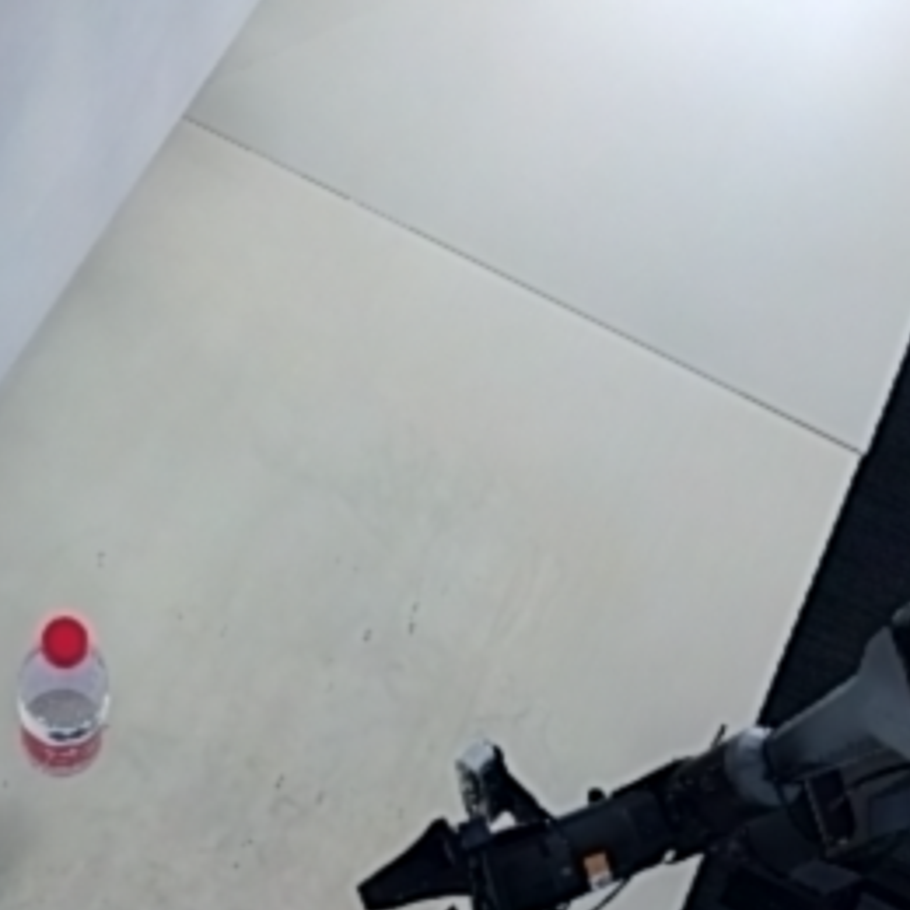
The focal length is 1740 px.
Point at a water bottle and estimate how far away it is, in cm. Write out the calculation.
Position in the image: (50, 747)
Opposite edges: (18, 707), (104, 707)
Apparent span = 104 - 18 = 86 px
True span ≈ 6.0 cm
Distance = focal length × true span / apparent span = 1740 × 6.0 / 86 = 121.4 cm
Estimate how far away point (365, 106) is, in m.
1.65
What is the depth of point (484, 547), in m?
1.50
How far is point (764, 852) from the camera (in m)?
1.38
